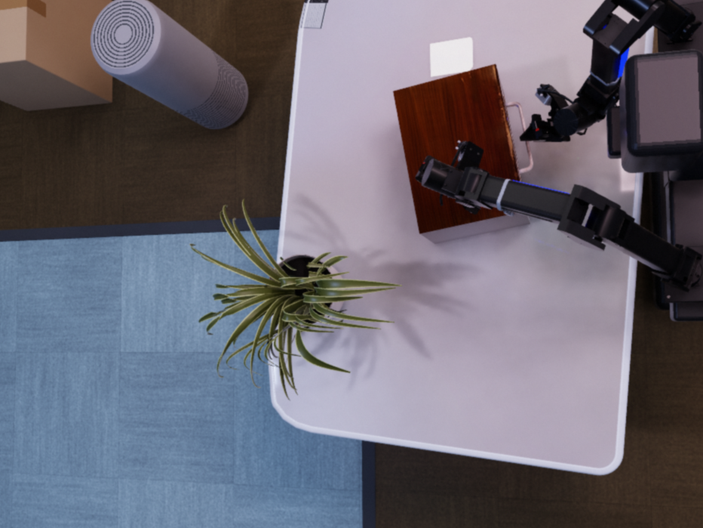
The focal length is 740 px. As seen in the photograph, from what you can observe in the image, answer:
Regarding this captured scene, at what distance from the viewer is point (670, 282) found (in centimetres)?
148.2

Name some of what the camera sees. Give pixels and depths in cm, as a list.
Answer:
- white card [460, 48]: 197.1 cm
- green plant [307, 284]: 182.6 cm

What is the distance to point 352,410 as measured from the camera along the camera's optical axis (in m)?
1.975

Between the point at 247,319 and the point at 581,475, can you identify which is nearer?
the point at 247,319

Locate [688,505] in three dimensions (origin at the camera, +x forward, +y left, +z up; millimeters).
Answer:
(2395, -1100, -788)

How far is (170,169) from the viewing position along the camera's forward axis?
302.3cm

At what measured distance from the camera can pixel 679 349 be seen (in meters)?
2.441

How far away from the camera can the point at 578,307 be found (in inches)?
72.30

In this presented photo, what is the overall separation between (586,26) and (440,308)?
816 mm

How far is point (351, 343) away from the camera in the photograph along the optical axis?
1991mm

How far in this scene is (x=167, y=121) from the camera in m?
3.046

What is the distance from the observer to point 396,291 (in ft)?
6.457

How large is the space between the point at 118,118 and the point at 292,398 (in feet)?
5.461

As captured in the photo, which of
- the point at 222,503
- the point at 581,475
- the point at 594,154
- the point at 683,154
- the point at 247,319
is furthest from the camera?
the point at 222,503

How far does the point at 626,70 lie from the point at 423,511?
1829mm

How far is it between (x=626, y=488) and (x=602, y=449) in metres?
0.783

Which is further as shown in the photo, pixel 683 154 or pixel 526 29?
pixel 526 29

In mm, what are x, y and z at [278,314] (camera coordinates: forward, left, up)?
(1792, 175, -122)
